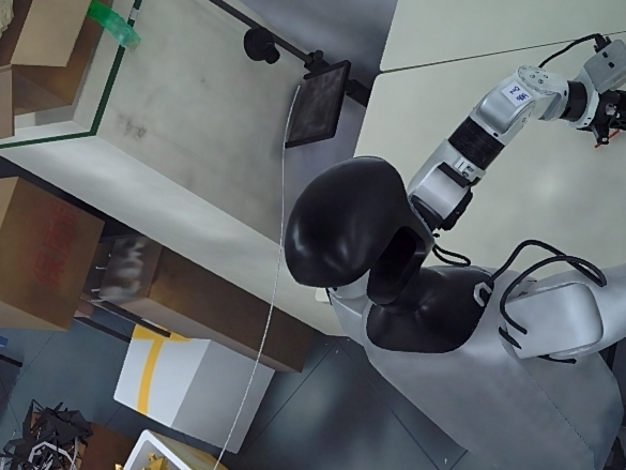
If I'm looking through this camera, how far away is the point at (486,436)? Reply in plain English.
Somewhere near 1.32 meters.

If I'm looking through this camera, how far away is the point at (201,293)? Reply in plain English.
Somewhere near 2.73 meters.

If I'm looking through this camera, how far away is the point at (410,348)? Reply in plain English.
Somewhere near 1.22 meters.

